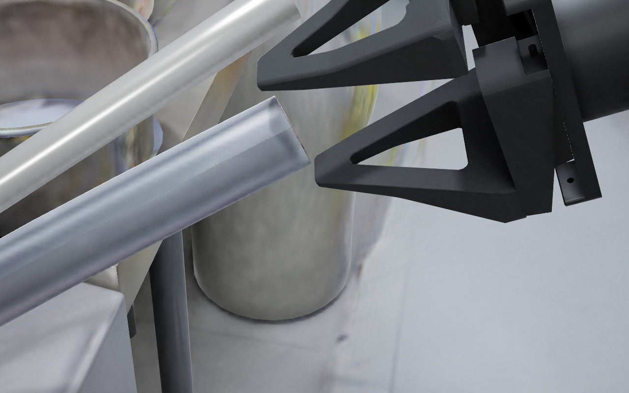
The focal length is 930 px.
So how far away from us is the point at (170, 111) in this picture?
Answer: The camera is separated from the point at (170, 111) by 585 mm.
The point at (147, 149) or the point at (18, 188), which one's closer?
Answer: The point at (18, 188) and the point at (147, 149) differ in depth, and the closer of them is the point at (18, 188).
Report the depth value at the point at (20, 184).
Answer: Relative to the camera, the point at (20, 184) sits at a depth of 355 mm.
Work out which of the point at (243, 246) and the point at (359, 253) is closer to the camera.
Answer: Of the two, the point at (243, 246) and the point at (359, 253), the one nearest the camera is the point at (243, 246).
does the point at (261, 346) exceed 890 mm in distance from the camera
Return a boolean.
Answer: true
